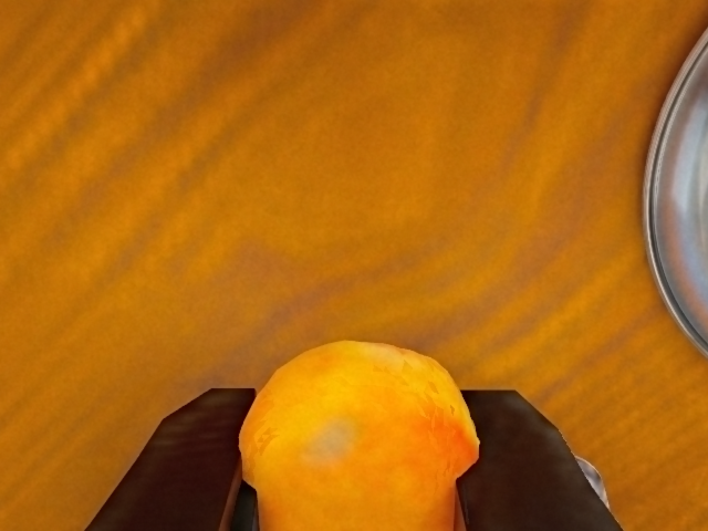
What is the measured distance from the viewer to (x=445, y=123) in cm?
16.5

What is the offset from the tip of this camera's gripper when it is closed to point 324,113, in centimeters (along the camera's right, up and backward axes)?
(-0.5, 5.2, -3.5)

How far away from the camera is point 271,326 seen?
183mm

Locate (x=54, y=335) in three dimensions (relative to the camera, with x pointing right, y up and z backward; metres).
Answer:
(-0.056, -0.013, -0.184)

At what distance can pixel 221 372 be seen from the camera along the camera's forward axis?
7.36 inches

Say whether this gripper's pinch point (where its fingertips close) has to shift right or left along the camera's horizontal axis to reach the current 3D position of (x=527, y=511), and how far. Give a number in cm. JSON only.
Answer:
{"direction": "right", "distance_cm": 1.8}

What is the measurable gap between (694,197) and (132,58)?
96 mm

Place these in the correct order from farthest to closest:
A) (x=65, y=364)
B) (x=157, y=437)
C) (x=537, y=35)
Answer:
(x=65, y=364) → (x=537, y=35) → (x=157, y=437)

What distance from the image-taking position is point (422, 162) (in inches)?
6.61

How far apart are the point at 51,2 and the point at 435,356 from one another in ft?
0.30

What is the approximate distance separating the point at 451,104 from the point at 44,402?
3.84 inches

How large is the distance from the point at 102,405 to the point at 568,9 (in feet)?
0.37

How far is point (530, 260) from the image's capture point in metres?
0.18

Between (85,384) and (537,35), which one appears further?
(85,384)

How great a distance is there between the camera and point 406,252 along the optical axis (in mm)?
175

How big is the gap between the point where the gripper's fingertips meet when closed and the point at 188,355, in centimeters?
6.5

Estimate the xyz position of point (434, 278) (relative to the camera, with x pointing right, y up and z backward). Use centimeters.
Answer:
(1.5, -0.2, -17.8)

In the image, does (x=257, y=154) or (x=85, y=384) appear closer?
(x=257, y=154)

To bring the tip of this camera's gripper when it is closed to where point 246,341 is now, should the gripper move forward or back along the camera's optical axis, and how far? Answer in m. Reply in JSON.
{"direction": "forward", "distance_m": 0.054}

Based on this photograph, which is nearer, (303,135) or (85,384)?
(303,135)

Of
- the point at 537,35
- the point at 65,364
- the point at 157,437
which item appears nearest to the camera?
the point at 157,437

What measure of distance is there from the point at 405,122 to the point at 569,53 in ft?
0.10

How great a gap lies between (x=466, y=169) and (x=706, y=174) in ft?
0.13

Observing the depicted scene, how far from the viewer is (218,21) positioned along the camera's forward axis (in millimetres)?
158

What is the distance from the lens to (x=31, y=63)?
16.2cm

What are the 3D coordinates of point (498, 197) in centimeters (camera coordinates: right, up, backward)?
(2.5, 1.2, -17.1)

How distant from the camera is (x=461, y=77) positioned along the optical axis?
0.16 m
